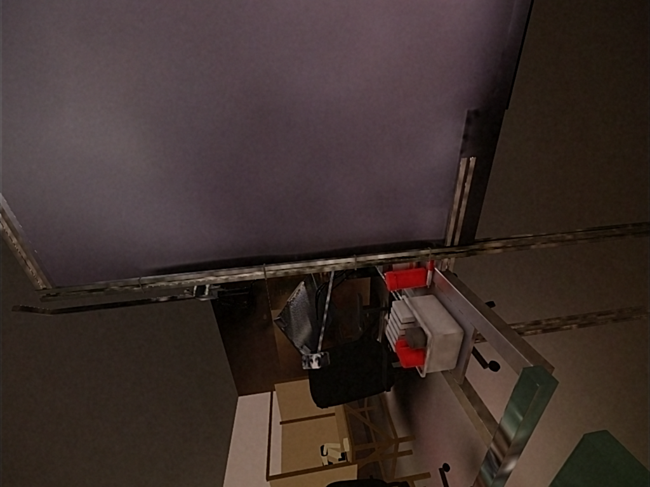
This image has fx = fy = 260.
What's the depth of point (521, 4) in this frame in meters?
0.435 m, roughly.
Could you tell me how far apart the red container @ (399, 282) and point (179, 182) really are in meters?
roughly 0.563 m
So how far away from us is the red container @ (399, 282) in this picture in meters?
About 0.702 m from the camera.
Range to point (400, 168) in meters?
0.529 m or so.
